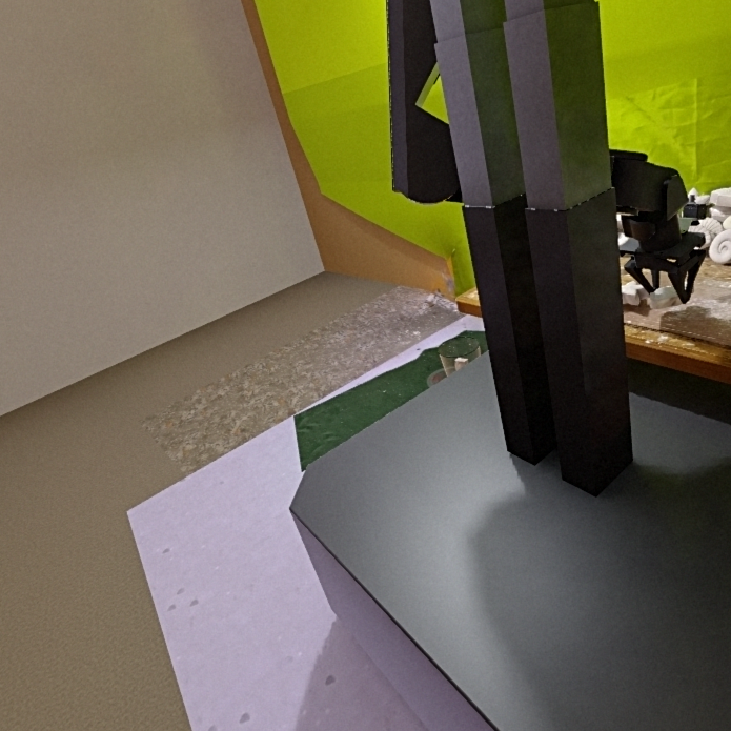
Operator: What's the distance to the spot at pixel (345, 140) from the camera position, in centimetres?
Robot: Around 192.6 cm.
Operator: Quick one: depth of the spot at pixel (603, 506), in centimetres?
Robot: Around 60.1 cm.
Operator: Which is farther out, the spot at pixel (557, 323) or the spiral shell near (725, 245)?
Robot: The spiral shell near (725, 245).
